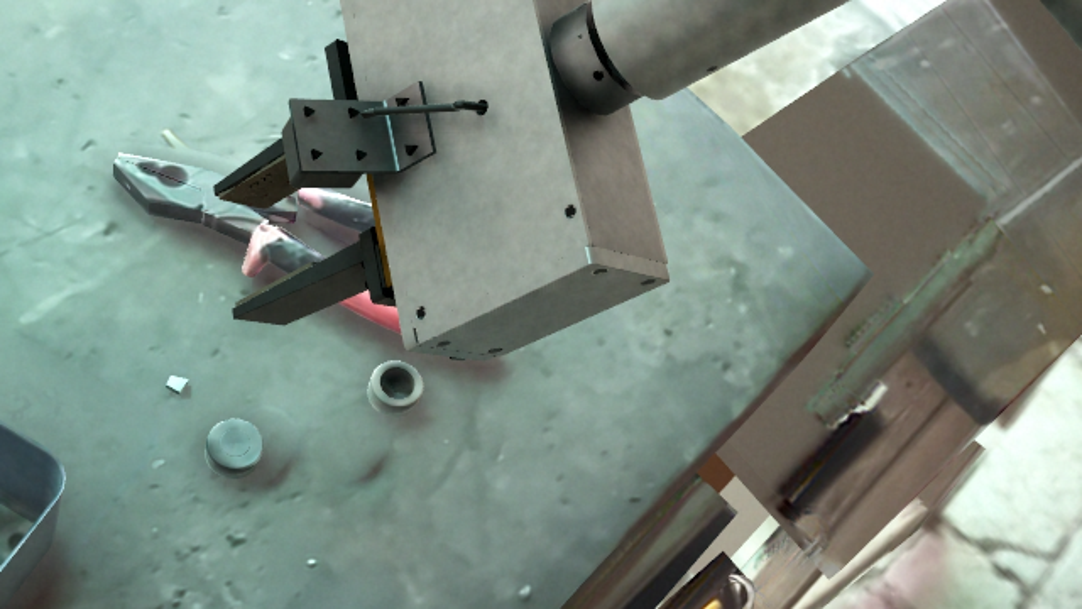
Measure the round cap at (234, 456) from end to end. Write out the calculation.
True size ≈ 2.4 cm
Endpoints: (234, 419), (234, 478)
Apparent size = 478 − 419 = 59 px
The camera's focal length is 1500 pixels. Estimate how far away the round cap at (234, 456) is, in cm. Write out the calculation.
Distance = focal length × true size ÷ apparent size = 1500 × 2.4 ÷ 59 = 61.0 cm
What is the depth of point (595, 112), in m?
0.492
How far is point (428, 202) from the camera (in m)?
0.507
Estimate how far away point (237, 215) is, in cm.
66.6
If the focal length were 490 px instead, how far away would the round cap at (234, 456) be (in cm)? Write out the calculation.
Distance = focal length × true size ÷ apparent size = 490 × 2.4 ÷ 59 = 19.9 cm
